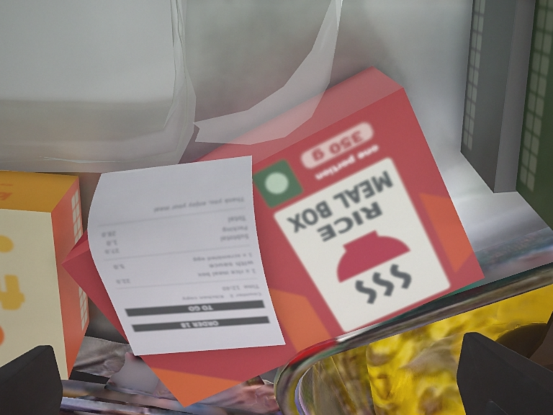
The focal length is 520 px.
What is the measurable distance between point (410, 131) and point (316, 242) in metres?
0.07

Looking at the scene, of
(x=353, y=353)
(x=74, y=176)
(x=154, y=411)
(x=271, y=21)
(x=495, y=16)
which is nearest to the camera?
(x=495, y=16)

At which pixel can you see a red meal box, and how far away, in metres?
(309,256), 0.252 metres

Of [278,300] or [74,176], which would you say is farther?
[74,176]

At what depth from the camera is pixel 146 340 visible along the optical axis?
265 mm

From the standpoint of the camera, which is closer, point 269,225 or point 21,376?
point 21,376

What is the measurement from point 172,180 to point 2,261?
0.334 feet

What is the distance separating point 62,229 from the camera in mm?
269

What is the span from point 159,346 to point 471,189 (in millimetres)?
198

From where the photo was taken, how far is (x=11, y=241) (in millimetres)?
256

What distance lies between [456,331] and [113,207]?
22.6cm

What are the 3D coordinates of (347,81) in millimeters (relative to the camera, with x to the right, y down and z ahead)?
(37, -65, 271)

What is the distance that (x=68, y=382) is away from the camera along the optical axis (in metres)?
0.35

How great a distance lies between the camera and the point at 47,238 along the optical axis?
0.26 metres

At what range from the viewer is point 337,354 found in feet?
1.17

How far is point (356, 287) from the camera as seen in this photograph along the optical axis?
0.26 metres

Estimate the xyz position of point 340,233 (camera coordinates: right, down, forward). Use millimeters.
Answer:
(30, 12, 247)

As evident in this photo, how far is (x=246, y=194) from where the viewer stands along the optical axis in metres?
0.23
